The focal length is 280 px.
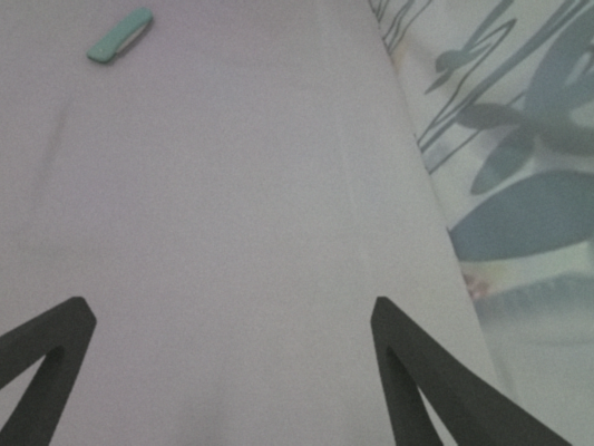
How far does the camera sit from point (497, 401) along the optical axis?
0.054 metres

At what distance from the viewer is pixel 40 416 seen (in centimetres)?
7.3

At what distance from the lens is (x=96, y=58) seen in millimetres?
275

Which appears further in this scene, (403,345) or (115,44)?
(115,44)

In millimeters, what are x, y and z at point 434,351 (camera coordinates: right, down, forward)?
(32, 31, 68)

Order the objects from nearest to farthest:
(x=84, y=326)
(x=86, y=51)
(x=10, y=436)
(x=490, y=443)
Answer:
(x=490, y=443), (x=10, y=436), (x=84, y=326), (x=86, y=51)

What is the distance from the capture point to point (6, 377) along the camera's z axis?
63 millimetres

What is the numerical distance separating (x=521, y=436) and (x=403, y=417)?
37 mm

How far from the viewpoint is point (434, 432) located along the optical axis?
0.077 metres

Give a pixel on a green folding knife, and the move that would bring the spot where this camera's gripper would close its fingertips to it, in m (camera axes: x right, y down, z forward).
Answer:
(123,40), offset (-0.170, -0.231, 0.197)

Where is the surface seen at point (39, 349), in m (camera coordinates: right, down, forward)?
(-0.072, 0.035, 0.072)

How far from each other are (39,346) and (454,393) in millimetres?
103

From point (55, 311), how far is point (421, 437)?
11.0cm

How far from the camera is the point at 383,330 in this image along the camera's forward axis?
8.9cm

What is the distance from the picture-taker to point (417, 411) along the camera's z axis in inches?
3.13

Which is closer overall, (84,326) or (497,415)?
(497,415)

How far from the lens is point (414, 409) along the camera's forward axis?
80mm
